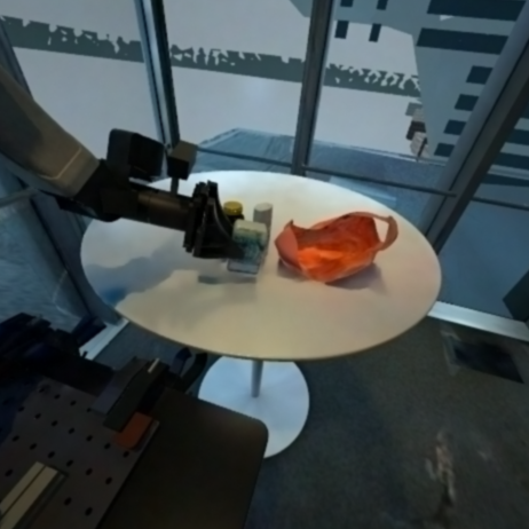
Wider than 43 cm? I mean the orange-red bag @ <314, 254>. Reply YES or NO.
Answer: NO
What is the distance between the camera and the orange-red bag @ <314, 254>? Roughly is fine.
Answer: approximately 61 cm
